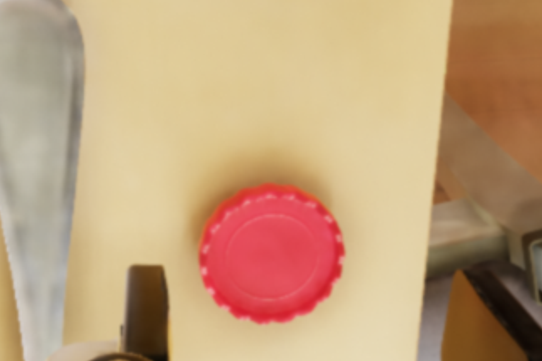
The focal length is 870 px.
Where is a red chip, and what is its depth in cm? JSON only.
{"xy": [287, 229], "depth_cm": 18.9}
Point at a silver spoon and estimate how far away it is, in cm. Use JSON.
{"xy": [24, 88], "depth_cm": 17.5}
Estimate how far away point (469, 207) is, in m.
0.578
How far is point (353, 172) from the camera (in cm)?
18.9
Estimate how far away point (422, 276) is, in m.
0.202
